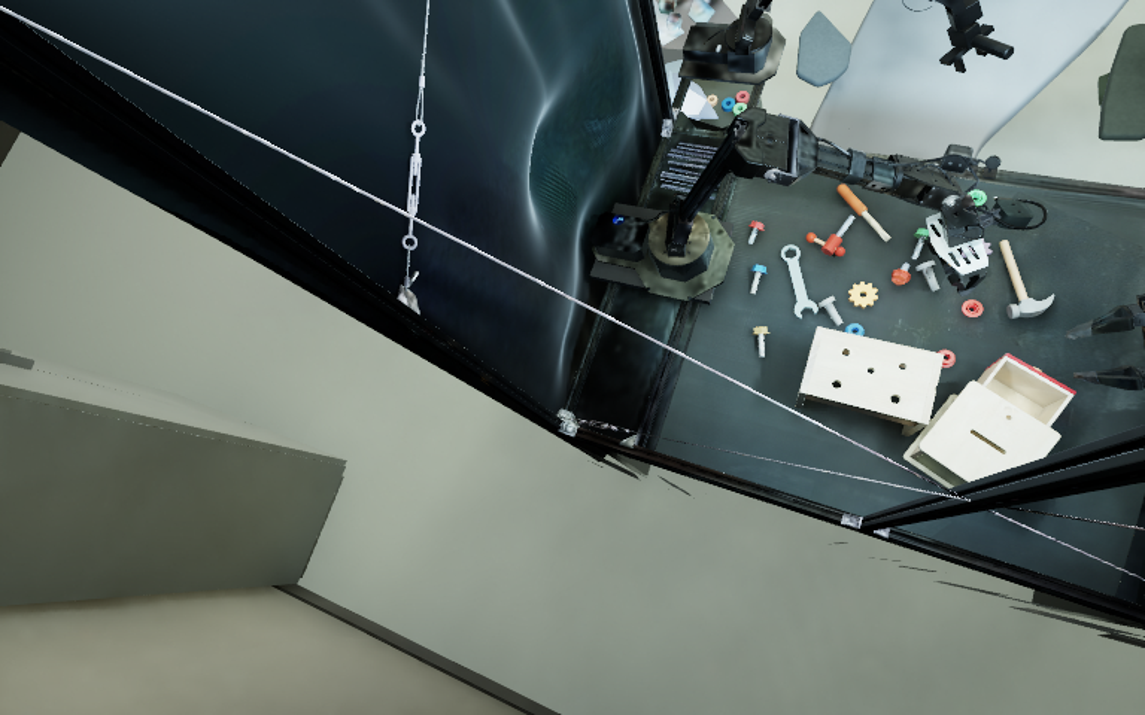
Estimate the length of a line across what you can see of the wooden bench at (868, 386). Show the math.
Actual size: about 13.5 cm
Endpoints: (862, 414), (880, 339)
Size in pixels = sqrt((880 - 862)^2 + (414 - 339)^2) = 77 px
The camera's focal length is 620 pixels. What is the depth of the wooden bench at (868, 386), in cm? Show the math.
Depth = focal length * actual size / size in pixels = 620 * 13.5 / 77 = 108.7 cm
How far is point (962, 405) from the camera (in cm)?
104.3
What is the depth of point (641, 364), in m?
1.329
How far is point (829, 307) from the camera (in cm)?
123.4
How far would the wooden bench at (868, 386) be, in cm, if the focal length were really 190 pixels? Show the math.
Depth = focal length * actual size / size in pixels = 190 * 13.5 / 77 = 33.3 cm
